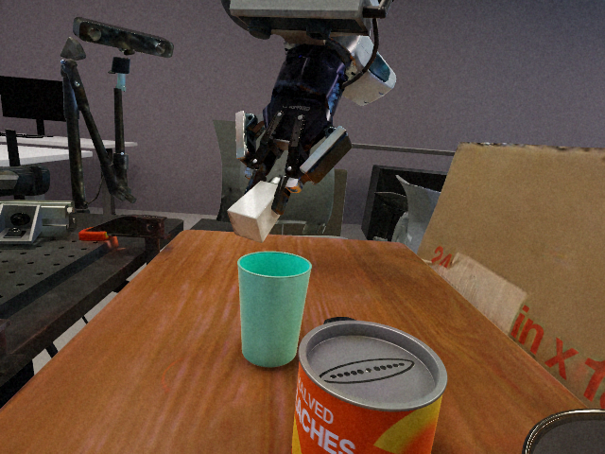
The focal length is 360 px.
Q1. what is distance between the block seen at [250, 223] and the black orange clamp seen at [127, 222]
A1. It comes to 19.2 cm.

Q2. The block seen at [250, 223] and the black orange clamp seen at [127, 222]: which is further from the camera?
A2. The black orange clamp sits farther back.

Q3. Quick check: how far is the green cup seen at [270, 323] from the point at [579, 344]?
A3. Estimated: 23.8 cm.

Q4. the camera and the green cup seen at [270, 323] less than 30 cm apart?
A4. Yes

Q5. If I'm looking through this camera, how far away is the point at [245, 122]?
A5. Looks like 40.8 cm.

